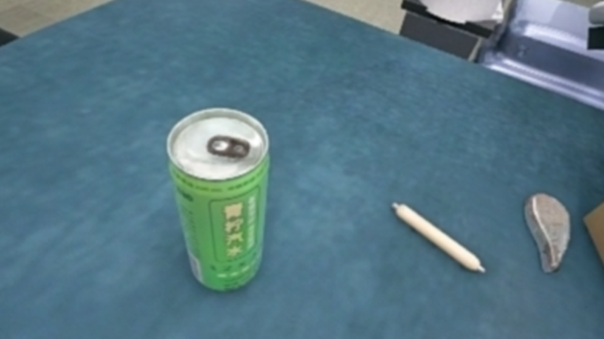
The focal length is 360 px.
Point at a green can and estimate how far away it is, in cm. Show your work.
Position in the image: (202, 163)
Endpoints: (176, 199), (266, 199)
Apparent span = 266 − 176 = 90 px
Physical span ≈ 5.2 cm
Depth = focal length × physical span ÷ apparent span = 360 × 5.2 ÷ 90 = 20.8 cm
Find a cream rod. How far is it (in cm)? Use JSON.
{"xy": [451, 246], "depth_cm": 33.1}
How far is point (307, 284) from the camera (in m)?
0.303
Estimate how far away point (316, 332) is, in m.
0.278
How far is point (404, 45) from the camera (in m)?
0.596
